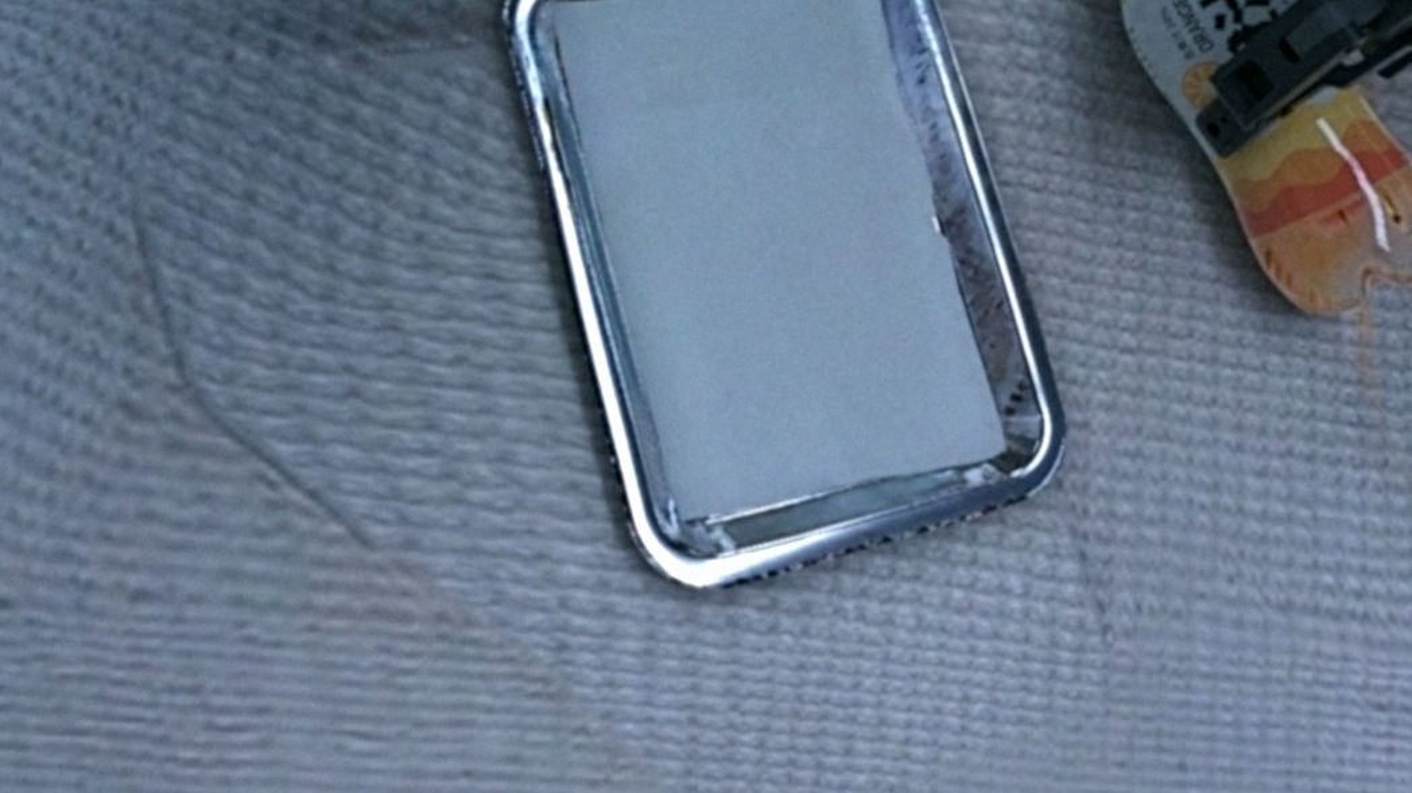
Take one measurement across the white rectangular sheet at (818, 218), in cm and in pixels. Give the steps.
Physical size: about 14.3 cm
Edges: (613, 273), (932, 189)
Apparent size = sqrt((932 - 613)^2 + (273 - 189)^2) = 330 px
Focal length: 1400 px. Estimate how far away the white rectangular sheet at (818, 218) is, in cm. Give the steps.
Distance = focal length * physical size / apparent size = 1400 * 14.3 / 330 = 60.7 cm
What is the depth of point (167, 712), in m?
0.495
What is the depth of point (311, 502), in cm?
52.0
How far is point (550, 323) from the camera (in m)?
0.552
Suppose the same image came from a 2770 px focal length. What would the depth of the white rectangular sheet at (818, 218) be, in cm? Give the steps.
Distance = focal length * physical size / apparent size = 2770 * 14.3 / 330 = 120.0 cm
